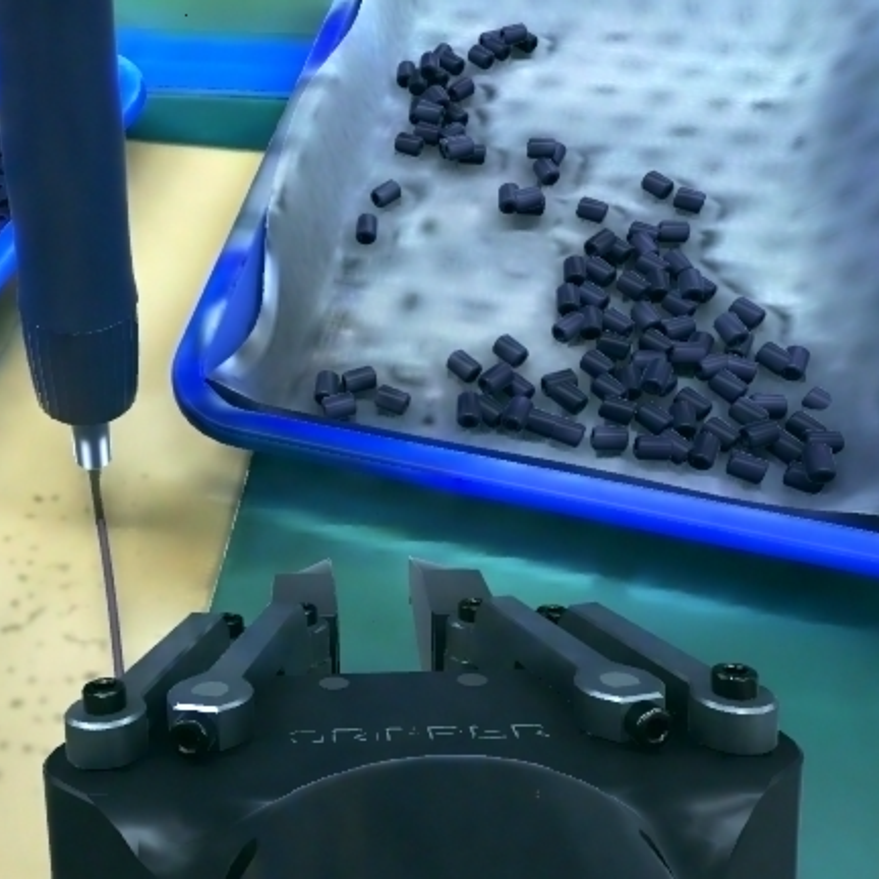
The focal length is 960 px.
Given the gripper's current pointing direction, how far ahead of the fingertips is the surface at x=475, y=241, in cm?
About 15.9 centimetres.
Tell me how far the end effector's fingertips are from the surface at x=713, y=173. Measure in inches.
It's 10.4 inches.
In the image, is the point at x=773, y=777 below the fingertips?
Yes.
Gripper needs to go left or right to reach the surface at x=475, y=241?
Going by the photo, right.
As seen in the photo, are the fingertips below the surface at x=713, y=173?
Yes.
